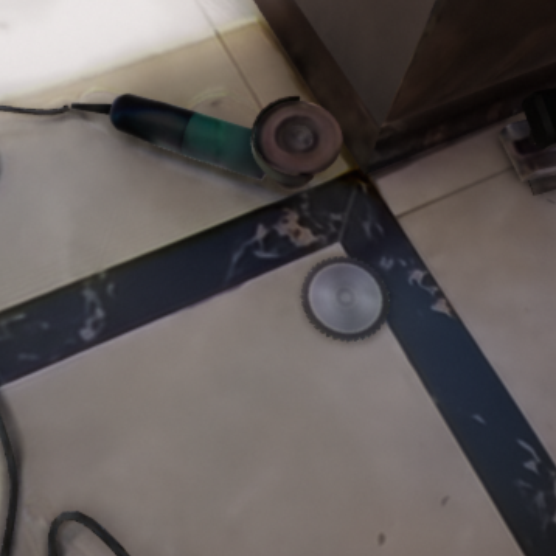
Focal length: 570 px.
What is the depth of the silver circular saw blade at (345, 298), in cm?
69.6
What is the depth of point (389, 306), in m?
0.69
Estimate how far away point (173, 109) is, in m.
0.74
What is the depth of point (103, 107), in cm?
77.2
